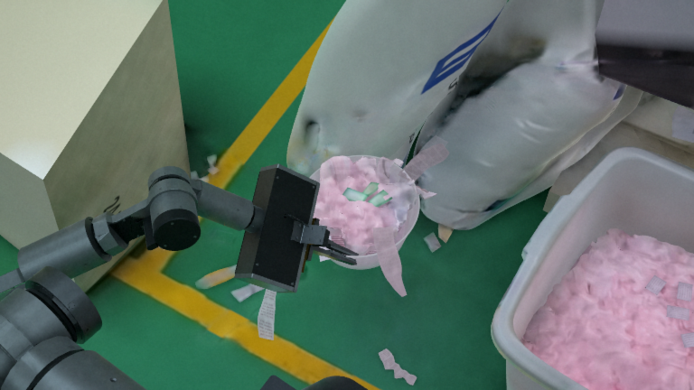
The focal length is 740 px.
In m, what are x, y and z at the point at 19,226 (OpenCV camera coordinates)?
(-0.551, 0.052, 1.238)

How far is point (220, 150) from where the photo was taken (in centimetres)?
153.6

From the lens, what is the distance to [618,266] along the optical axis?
3.756 ft

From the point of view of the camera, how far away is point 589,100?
1.056 metres

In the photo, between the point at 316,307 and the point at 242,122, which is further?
the point at 242,122

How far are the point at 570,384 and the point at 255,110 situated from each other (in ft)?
3.070

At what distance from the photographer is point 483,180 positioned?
1293 millimetres

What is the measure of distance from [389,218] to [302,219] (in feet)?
0.539

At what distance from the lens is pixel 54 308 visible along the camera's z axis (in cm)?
61.8

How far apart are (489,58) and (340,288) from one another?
19.22 inches

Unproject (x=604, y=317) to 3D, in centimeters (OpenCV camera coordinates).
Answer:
(38.5, 18.3, 109.7)

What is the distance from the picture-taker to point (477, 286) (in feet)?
4.364

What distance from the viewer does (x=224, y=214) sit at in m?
0.940

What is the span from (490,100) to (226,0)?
34.46 inches

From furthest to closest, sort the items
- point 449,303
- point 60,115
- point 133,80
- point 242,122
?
point 242,122 → point 449,303 → point 133,80 → point 60,115

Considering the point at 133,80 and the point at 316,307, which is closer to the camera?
the point at 133,80

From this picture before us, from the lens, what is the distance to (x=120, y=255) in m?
1.391

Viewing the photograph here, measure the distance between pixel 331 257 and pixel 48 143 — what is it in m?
0.418

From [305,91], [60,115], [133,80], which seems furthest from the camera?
[305,91]

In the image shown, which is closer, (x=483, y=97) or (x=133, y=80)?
(x=133, y=80)

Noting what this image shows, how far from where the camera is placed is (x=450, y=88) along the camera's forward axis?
1.193 meters

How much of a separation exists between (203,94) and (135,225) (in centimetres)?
79.2

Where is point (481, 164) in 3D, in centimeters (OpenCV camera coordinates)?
(23.1, -5.2, 126.4)
